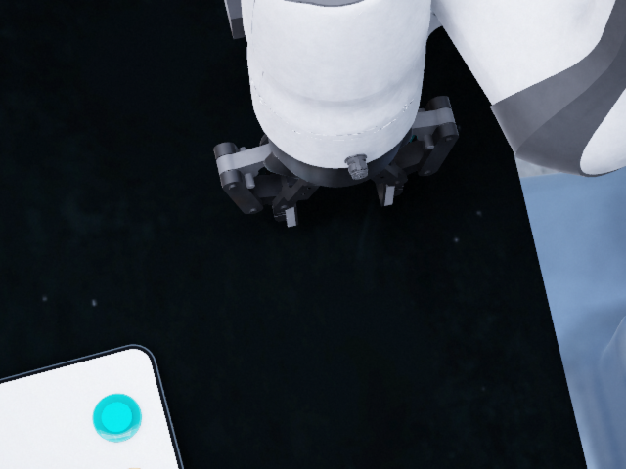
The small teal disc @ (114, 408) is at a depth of 103.8 centimeters.
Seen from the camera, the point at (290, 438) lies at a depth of 104.3 centimeters.
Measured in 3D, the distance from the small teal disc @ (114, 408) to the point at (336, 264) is 16.4 centimeters.
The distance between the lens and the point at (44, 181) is 110.0 centimeters.
